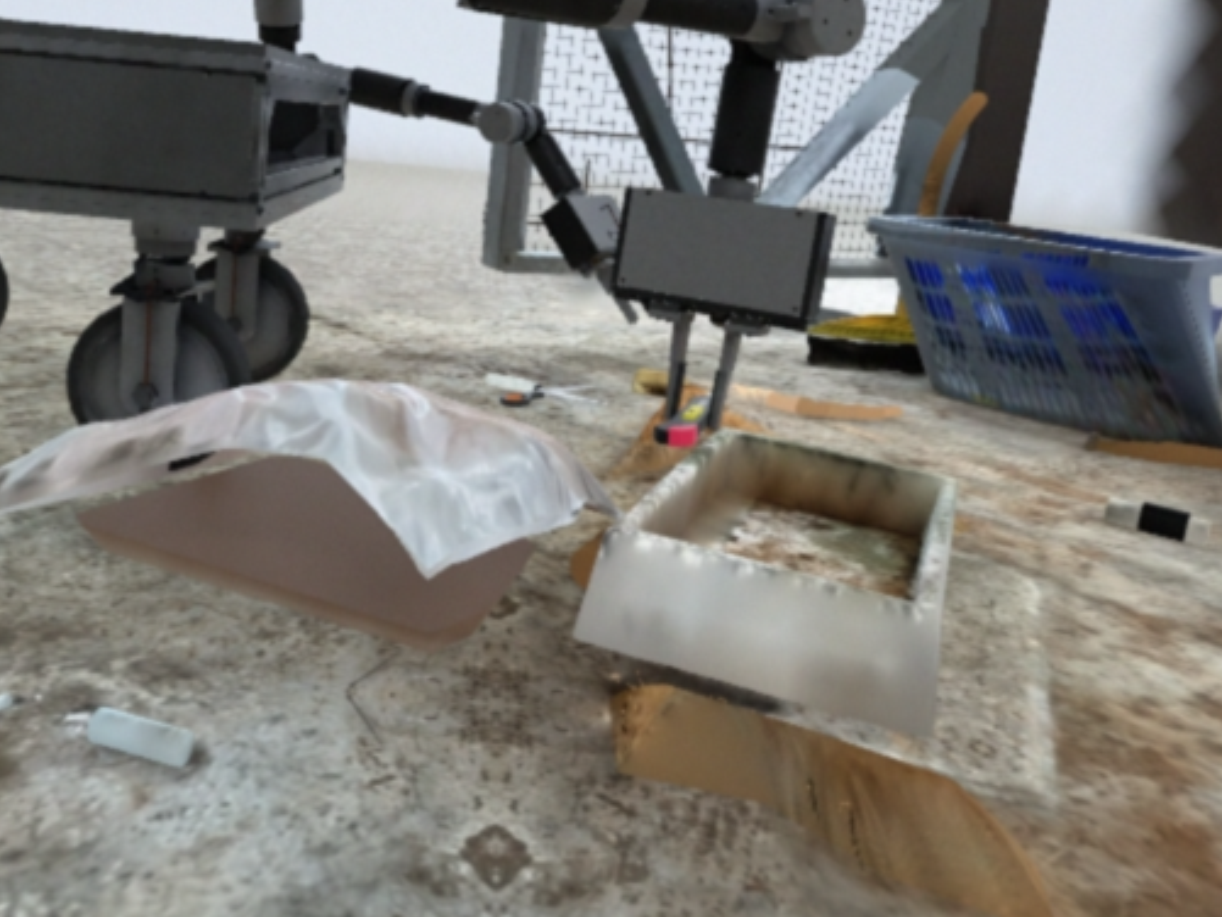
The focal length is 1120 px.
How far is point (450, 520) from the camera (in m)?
0.676
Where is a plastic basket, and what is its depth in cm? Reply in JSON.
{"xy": [1096, 352], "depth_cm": 141.2}
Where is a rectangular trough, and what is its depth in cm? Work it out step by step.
Location: (701, 581)
Opposite edges: (612, 525), (943, 608)
Size in pixels = √((943 - 612)² + (608 - 525)²) = 341 px
Actual size ≈ 21.2 cm
Distance from the camera = focal length · actual size / size in pixels = 1120 · 21.2 / 341 = 69.6 cm
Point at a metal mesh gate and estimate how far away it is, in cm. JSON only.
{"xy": [954, 28], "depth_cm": 190.1}
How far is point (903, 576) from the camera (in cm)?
86.6
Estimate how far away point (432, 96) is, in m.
1.493
